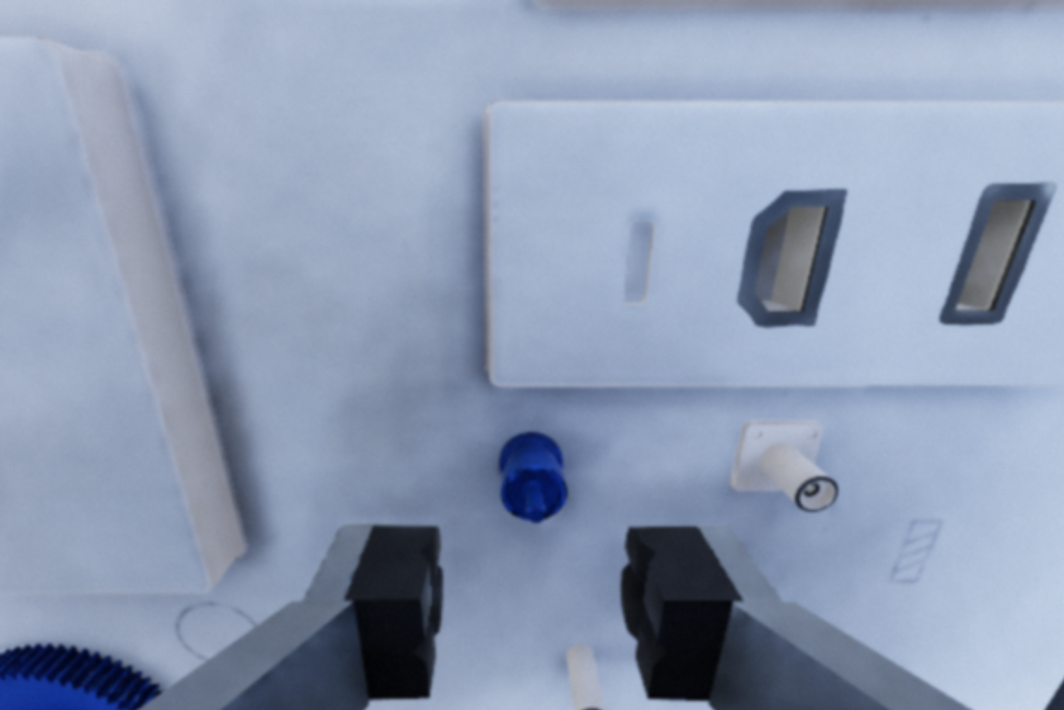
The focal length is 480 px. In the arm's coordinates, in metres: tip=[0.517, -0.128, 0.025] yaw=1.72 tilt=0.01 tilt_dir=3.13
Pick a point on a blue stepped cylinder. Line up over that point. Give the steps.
Blue stepped cylinder: pixel (534, 499)
Going straight down, the gripper lands at: (525, 483)
Offset right in the image ≈ 0.002 m
Offset up in the image ≈ 0.000 m
Image right, in the arm's axes = (cos(yaw), sin(yaw)) = (cos(1.72), sin(1.72)) = (-0.149, 0.989)
Image up, in the arm's axes = (-sin(yaw), cos(yaw)) = (-0.989, -0.149)
Move = offset right × image right + offset up × image up = 0.002 × (-0.149, 0.989) + 0.000 × (-0.989, -0.149) = (0.000, 0.002) m
New position = tip + move = (0.517, -0.128) + (0.000, 0.002) = (0.517, -0.126) m
Distance to move = √(0.000² + 0.002²) = 0.002 m
Lined up to begin with (within 0.02 m)? 0.002 < 0.02, so yes
